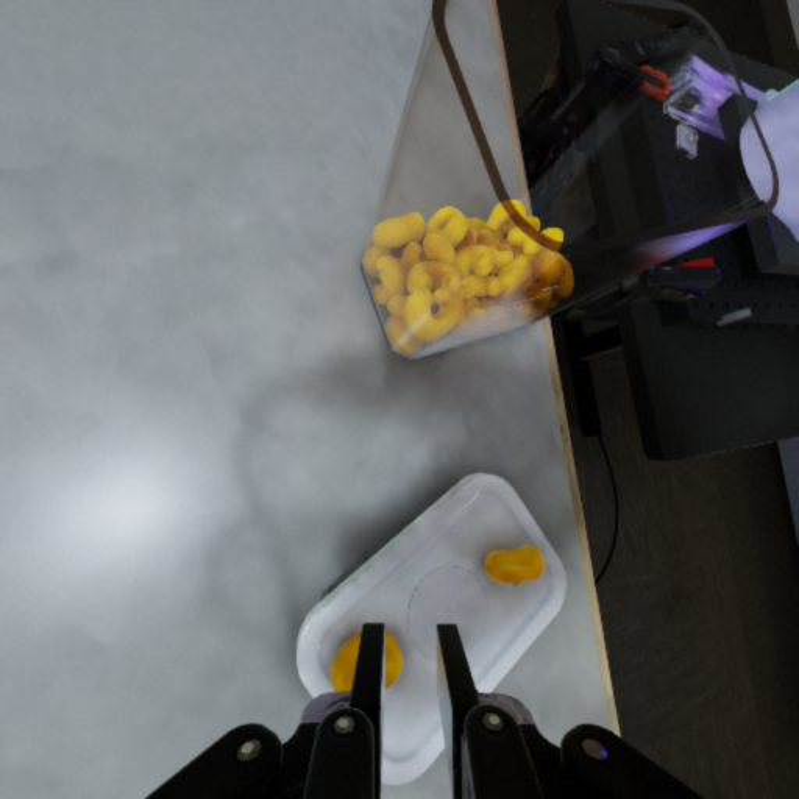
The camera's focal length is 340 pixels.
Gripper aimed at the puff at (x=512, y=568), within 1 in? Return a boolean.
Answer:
false
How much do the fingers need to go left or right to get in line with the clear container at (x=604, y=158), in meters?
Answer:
0.124 m right to line up with the clear container at (x=604, y=158).
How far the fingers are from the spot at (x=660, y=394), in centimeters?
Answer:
About 37.7 cm from the spot at (x=660, y=394).
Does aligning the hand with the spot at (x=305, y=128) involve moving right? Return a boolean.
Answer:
false
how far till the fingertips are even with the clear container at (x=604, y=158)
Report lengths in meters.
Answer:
Approximately 0.077 m.
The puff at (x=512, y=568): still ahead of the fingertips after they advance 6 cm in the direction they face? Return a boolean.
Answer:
true
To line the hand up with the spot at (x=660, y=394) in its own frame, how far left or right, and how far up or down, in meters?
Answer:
The in-plane displacement from the gripper axis to the spot at (x=660, y=394) amounts to 0.271 m right and 0.113 m up.
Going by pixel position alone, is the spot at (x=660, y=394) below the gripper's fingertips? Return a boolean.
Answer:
False.
